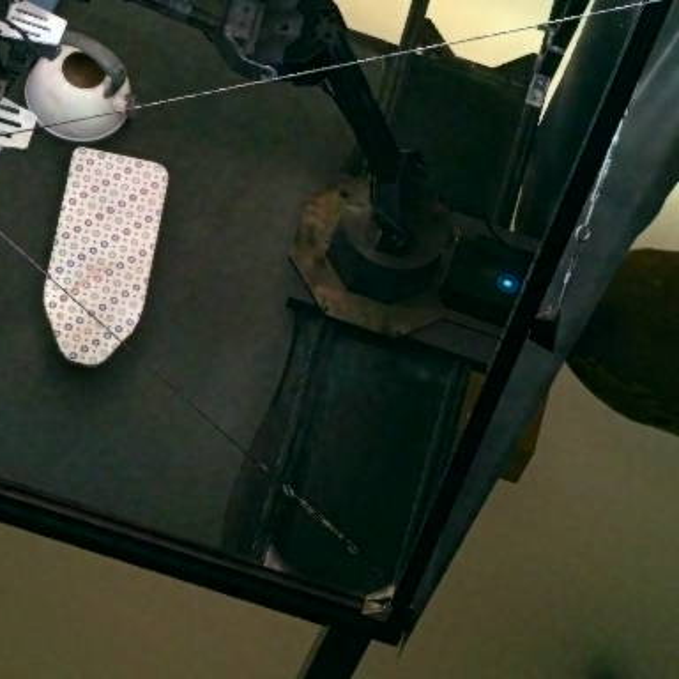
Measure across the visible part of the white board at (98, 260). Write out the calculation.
True span ≈ 11.5 cm
Opposite edges: (51, 250), (150, 271)
Apparent span = √((150 - 51)² + (271 - 250)²) = 101 px
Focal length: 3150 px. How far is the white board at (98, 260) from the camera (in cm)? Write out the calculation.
Depth = focal length · true span / apparent span = 3150 · 11.5 / 101 = 358.7 cm
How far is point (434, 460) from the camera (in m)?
3.56
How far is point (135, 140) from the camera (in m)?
3.71
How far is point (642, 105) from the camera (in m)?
2.87
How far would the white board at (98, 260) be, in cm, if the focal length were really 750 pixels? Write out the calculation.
Depth = focal length · true span / apparent span = 750 · 11.5 / 101 = 85.4 cm
